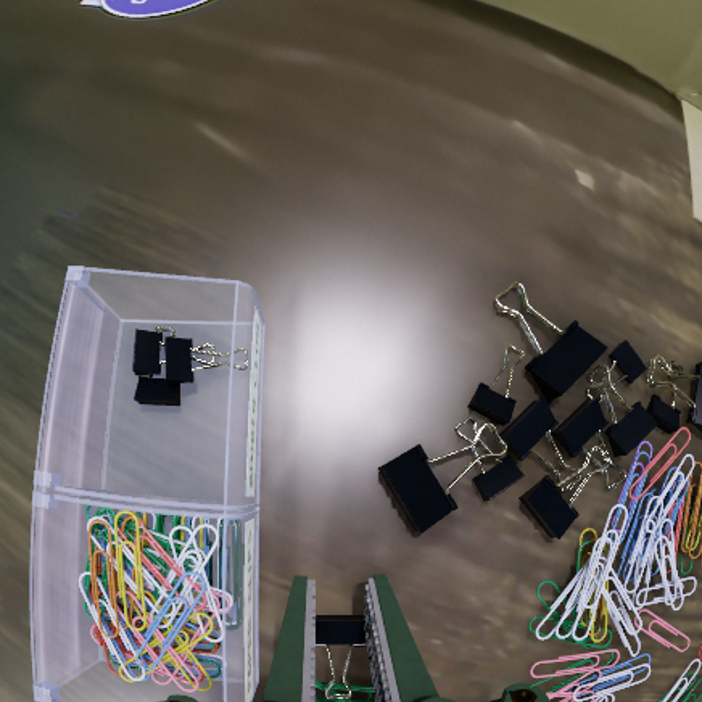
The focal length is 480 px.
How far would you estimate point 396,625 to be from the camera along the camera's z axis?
130mm

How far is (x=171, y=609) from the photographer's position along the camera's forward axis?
0.522 ft

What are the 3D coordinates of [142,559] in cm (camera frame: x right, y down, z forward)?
(-7.5, 8.1, 15.7)

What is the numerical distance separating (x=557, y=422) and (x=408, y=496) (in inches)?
3.03

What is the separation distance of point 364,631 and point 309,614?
33 mm

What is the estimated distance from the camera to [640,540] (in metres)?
0.186

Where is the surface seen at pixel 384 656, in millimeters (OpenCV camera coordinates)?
(10, 86, 116)

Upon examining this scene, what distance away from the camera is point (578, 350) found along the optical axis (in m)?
0.210

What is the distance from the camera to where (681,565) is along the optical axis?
0.624 feet

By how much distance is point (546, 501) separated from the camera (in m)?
0.192

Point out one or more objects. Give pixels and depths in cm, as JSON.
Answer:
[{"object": "binder clip", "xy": [343, 631], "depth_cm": 15.7}]

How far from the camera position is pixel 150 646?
0.149m

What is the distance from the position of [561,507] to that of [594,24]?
1.134 feet

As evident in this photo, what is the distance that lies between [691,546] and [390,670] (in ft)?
0.583

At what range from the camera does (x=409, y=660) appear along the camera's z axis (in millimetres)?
113
